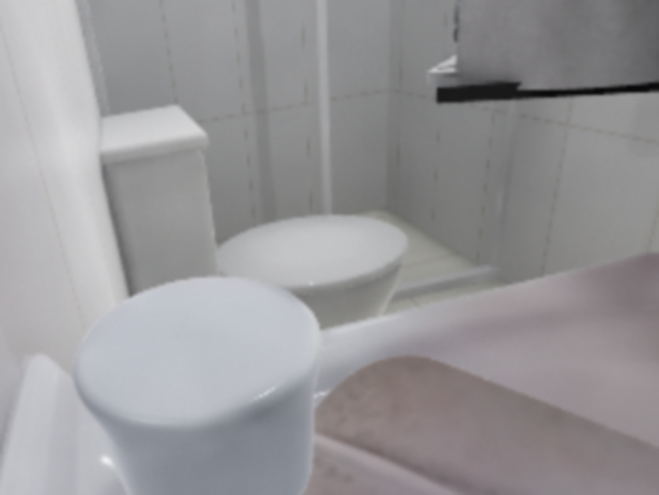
> Check which of point x=630, y=116 and the white tap knob at x=245, y=393 is farther from the camera.
Point x=630, y=116.
> Give the depth of point x=595, y=153 relative to the camera.
Around 148.5cm.
> Check if point x=161, y=203 is closer to camera than point x=298, y=491. True or false?
False.
> Estimate the camera's range to point x=425, y=431.
Around 14.2cm.
> So which is further, point x=323, y=81 or point x=16, y=468?
Point x=323, y=81.
> How much distance lies between the white tap knob at x=245, y=393 and point x=630, y=116, point to point?
Around 150.8cm.
> In the actual world, point x=298, y=491 is how far from point x=323, y=81?
Around 137.7cm.
